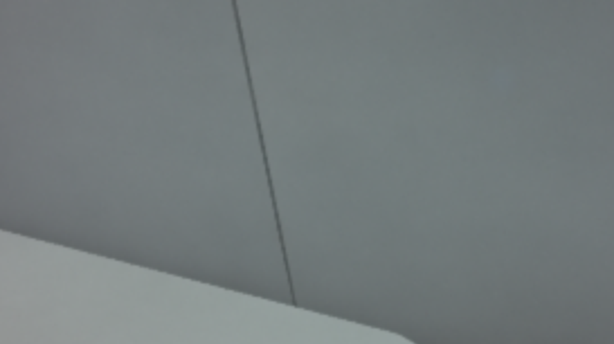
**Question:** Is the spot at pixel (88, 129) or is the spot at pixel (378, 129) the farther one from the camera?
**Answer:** spot at pixel (88, 129)

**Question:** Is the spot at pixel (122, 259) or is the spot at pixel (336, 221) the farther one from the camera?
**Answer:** spot at pixel (122, 259)

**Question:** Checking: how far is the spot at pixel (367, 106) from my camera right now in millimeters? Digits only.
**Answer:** 560

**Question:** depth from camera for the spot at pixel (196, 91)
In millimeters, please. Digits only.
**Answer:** 629

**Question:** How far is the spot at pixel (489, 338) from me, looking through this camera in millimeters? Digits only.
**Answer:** 571

